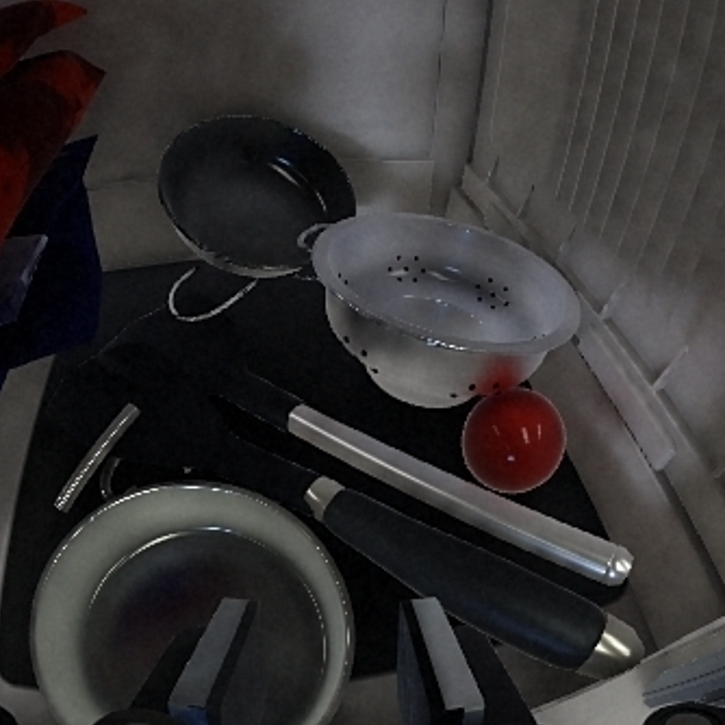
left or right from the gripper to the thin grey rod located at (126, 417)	left
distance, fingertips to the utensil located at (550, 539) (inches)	2.5
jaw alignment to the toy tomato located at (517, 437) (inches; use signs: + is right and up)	[2.3, 1.2]
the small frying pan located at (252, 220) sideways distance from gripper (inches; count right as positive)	-1.6
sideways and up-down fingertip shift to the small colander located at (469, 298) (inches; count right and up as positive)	[2.3, 3.4]
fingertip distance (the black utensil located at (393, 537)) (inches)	2.0
